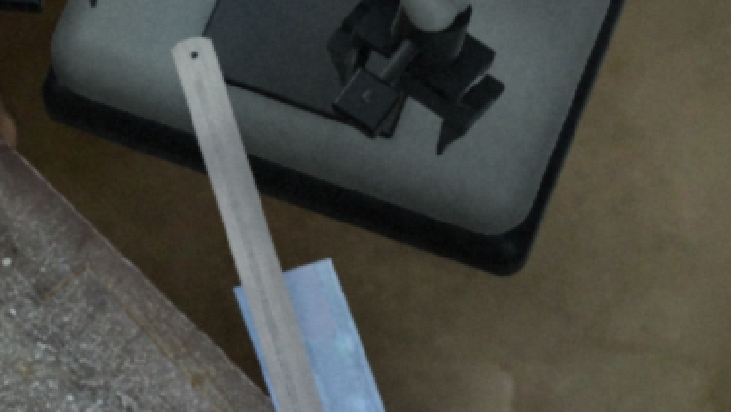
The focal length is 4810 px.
Camera-to-spot at 259,276 range, in cm? Number only.
353
Distance of the spot at 105,39 from the lens, in cm? Number only.
446
I'd like the distance from the camera to the spot at 296,171. [cm] Number only.
450
Tell me if the spot at 475,197 is beyond 1100 cm from the camera. Write 1 for yes and 0 for no.
0
what is distance between the spot at 131,51 and the spot at 475,197
[cm] Number only.
35
What's the range from the camera to the spot at 261,14, in cm? Number only.
446
The spot at 131,51 is how far from the camera, in cm? Number only.
445
What's the distance to the spot at 479,30 from the camera position, in cm? Number only.
446
